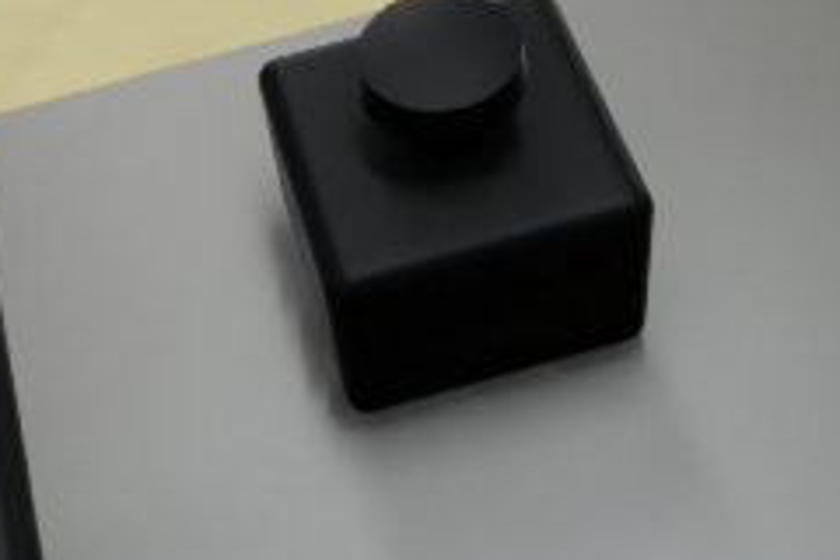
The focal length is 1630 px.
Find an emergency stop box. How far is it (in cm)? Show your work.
Position in the image: (544, 225)
Edge pixels: (294, 237), (622, 136)
Size in the image = √((622 − 294)² + (237 − 136)²) = 343 px
Actual size ≈ 8.2 cm
Depth = focal length × actual size / size in the image = 1630 × 8.2 / 343 = 39.0 cm
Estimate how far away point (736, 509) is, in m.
0.39
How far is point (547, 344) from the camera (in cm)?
40.7
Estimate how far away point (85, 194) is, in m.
0.47
